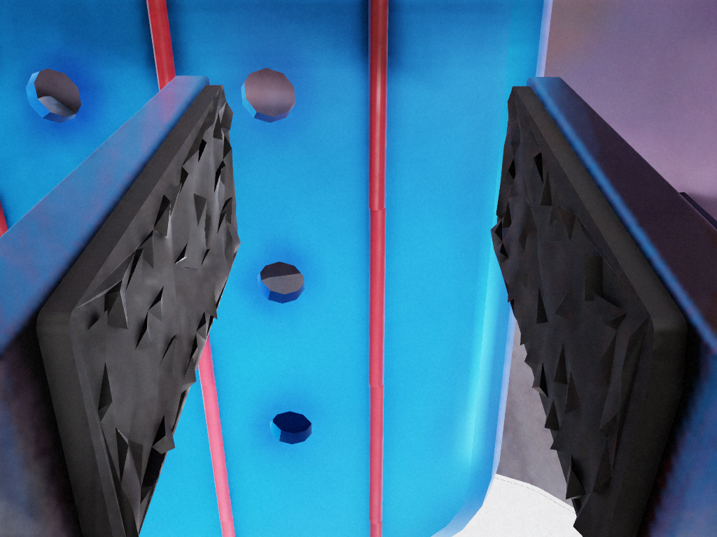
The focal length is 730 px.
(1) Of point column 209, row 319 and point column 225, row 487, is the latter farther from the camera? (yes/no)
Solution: yes
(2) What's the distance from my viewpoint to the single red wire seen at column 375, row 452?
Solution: 0.181 m
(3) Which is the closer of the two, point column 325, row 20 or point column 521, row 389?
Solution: point column 325, row 20
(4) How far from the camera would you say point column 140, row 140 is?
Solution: 0.068 m
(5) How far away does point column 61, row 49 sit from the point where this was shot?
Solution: 0.138 m
